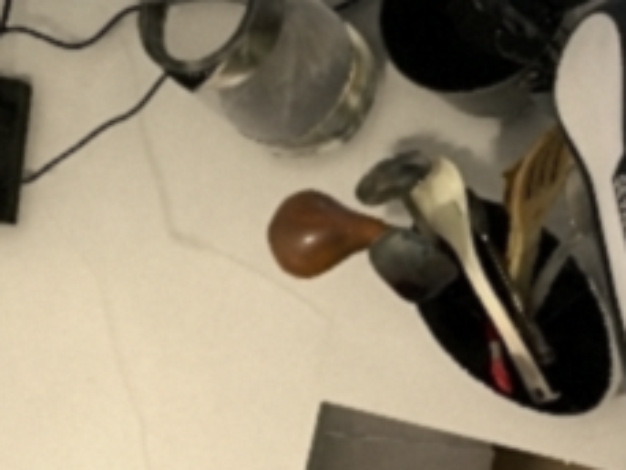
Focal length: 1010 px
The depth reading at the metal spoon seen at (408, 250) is 80.6 centimetres.
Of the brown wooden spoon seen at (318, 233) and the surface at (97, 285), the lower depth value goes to the brown wooden spoon seen at (318, 233).
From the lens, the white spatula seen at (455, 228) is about 86.1 centimetres away.
